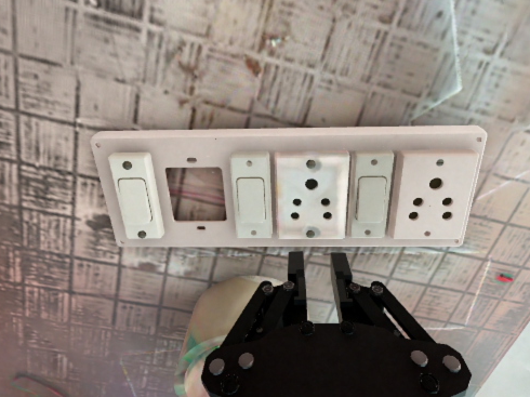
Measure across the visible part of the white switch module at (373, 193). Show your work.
True size ≈ 2.3 cm
Opposite edges: (349, 192), (389, 195)
Apparent size = √((389 − 349)² + (195 − 192)²) = 40 px
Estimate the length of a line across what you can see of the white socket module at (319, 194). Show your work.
True size ≈ 4.2 cm
Opposite edges: (275, 194), (346, 194)
Apparent size = 346 − 275 = 71 px
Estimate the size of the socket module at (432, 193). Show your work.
True size ≈ 4.4 cm
Opposite edges: (392, 189), (469, 198)
Apparent size = √((469 − 392)² + (198 − 189)²) = 78 px
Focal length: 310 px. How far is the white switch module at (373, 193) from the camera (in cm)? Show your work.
Distance from the camera = focal length × true size / apparent size = 310 × 2.3 / 40 = 17.8 cm
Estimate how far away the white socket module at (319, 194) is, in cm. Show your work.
Distance from the camera = focal length × true size / apparent size = 310 × 4.2 / 71 = 18.3 cm
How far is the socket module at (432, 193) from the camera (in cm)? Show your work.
Distance from the camera = focal length × true size / apparent size = 310 × 4.4 / 78 = 17.5 cm
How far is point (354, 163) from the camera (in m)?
0.18
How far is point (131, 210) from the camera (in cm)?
18.9
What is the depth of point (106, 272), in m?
0.23
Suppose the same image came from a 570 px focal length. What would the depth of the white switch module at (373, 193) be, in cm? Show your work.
Distance from the camera = focal length × true size / apparent size = 570 × 2.3 / 40 = 32.8 cm
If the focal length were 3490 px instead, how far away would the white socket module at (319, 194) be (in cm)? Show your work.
Distance from the camera = focal length × true size / apparent size = 3490 × 4.2 / 71 = 206.5 cm
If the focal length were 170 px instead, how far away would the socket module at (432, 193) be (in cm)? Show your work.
Distance from the camera = focal length × true size / apparent size = 170 × 4.4 / 78 = 9.6 cm
